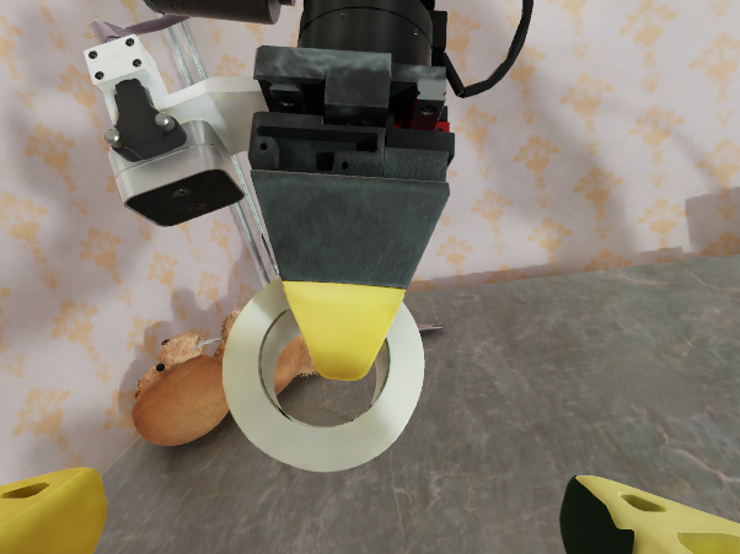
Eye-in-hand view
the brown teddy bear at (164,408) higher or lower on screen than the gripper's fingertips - Higher.
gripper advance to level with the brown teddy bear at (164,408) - 30 centimeters.
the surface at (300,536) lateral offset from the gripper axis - Left by 4 centimeters.
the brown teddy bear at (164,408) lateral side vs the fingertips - Left.
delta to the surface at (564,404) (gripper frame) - Right by 19 centimeters, then down by 17 centimeters, then forward by 25 centimeters.
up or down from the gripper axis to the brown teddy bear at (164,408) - Down.
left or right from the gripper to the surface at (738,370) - Right.
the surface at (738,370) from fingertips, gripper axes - Right by 32 centimeters, then down by 13 centimeters, then forward by 24 centimeters.
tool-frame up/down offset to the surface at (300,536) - Down by 23 centimeters.
